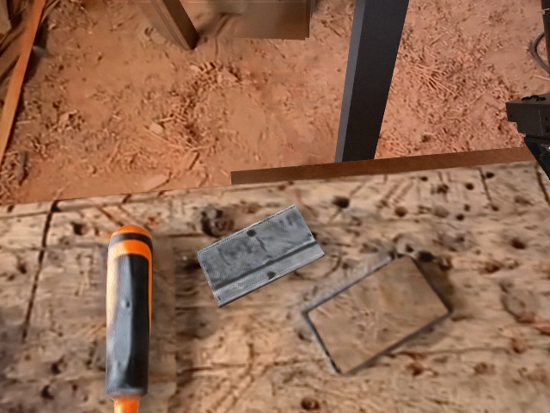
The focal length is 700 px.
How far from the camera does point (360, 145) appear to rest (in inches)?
34.35

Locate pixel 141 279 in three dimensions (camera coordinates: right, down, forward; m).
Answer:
(-0.090, 0.049, 0.468)

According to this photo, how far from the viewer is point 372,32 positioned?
0.694 metres

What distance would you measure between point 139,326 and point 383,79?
429 mm

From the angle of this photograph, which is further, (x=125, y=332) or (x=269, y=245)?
(x=269, y=245)

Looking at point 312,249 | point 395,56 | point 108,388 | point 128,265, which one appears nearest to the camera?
point 108,388

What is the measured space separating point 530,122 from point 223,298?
0.769 ft

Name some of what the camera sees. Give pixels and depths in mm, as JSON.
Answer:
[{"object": "orange black screwdriver", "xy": [123, 368], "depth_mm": 438}, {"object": "grey metal block", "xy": [256, 267], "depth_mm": 494}]

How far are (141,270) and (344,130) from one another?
44.9 cm

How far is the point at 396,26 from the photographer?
69.0cm

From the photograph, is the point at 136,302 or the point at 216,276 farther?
the point at 216,276

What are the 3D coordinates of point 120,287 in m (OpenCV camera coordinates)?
(-0.102, 0.054, 0.462)

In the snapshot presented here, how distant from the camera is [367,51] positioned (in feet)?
2.357

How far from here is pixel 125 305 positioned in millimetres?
456

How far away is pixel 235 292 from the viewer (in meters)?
0.484

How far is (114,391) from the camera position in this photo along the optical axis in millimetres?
435

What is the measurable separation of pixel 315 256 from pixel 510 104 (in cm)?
16.9

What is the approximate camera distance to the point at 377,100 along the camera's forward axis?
0.793 metres
